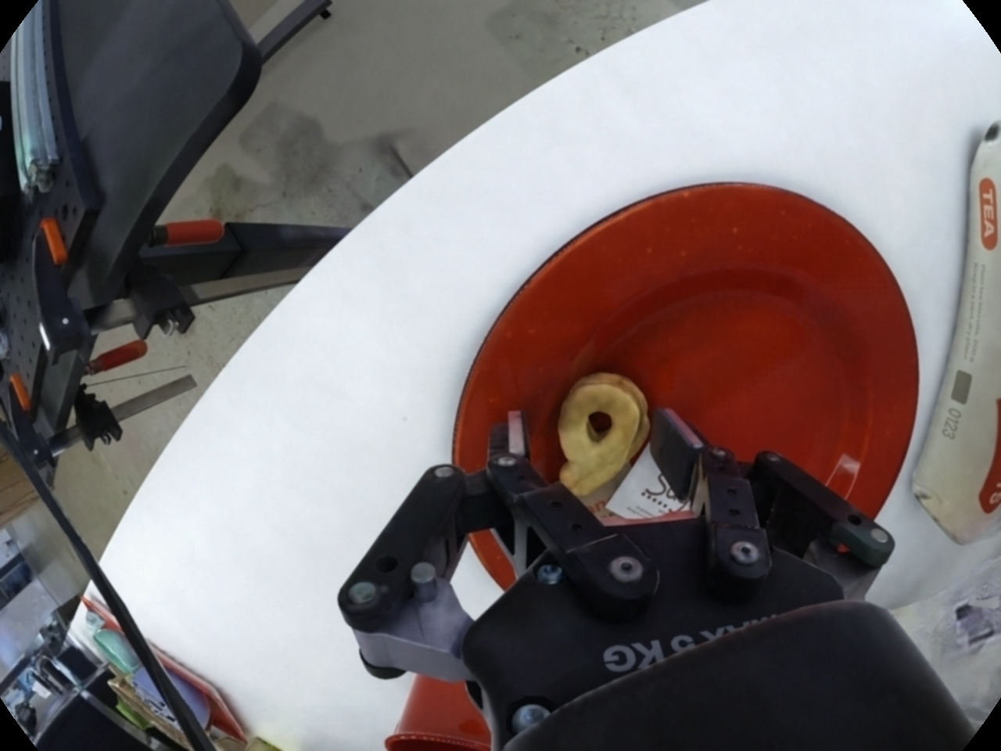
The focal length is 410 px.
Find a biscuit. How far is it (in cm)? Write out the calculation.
Position in the image: (600, 454)
Edges: (567, 458), (635, 386)
Apparent span = sqrt((635 - 567)^2 + (458 - 386)^2) = 99 px
True span: about 4.3 cm
Distance from the camera = focal length * true span / apparent span = 410 * 4.3 / 99 = 17.8 cm
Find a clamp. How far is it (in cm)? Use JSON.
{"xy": [152, 288], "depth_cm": 21.5}
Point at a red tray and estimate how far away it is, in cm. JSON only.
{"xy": [221, 724], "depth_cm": 44.8}
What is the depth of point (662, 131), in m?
0.144
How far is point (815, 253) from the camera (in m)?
0.133
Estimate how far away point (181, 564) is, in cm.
27.5
